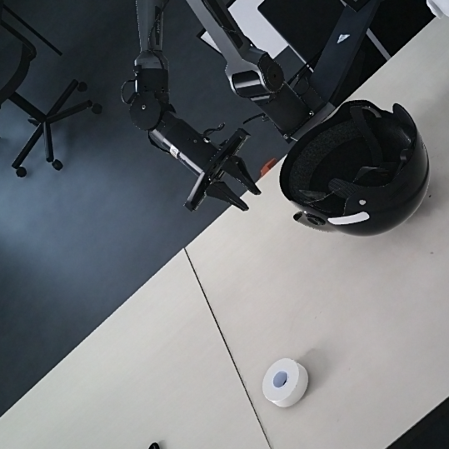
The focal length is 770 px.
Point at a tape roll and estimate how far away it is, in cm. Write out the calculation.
Position in the image: (281, 393)
Endpoints: (273, 402), (297, 362)
Size in the image = √((297 − 273)² + (402 − 362)²) = 47 px
Physical size ≈ 7.3 cm
Depth = focal length × physical size ÷ size in the image = 770 × 7.3 ÷ 47 = 119.6 cm
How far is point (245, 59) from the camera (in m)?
1.444
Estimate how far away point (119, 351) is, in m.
1.561
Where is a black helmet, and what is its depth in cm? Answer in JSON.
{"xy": [361, 156], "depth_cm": 133.7}
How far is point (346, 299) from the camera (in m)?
1.262
